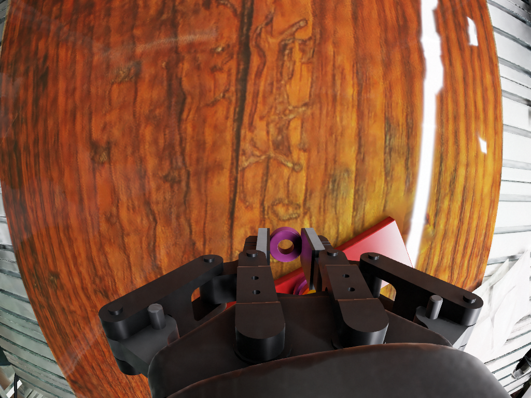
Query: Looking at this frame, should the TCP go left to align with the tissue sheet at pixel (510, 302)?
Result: No
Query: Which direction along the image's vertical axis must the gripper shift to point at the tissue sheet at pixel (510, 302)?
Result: down
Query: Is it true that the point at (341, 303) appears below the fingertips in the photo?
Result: Yes
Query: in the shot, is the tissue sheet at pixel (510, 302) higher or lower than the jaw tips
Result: Lower
